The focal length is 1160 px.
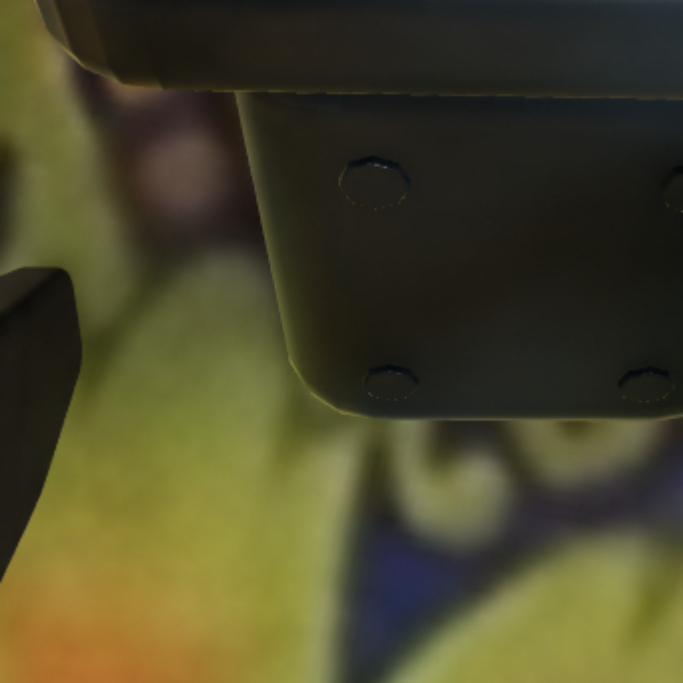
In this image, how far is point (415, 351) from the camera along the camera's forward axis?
0.15 metres

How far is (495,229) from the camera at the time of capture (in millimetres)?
129

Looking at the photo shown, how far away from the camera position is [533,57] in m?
0.10

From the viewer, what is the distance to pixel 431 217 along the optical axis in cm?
12.8

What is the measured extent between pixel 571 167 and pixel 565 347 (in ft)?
0.11

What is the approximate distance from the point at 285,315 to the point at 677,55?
7.1 centimetres

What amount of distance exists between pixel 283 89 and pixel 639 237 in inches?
1.76

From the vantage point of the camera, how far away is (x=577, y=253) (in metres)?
0.13

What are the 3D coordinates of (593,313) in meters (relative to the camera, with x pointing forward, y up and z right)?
(0.141, 0.003, 0.031)

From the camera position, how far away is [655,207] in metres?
0.12

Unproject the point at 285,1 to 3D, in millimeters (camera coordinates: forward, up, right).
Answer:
(102, 30, -5)

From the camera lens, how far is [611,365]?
0.15 metres

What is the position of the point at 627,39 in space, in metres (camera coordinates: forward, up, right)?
(0.101, 0.027, 0.026)

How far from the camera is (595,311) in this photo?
0.14 metres

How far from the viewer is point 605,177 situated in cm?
12.0
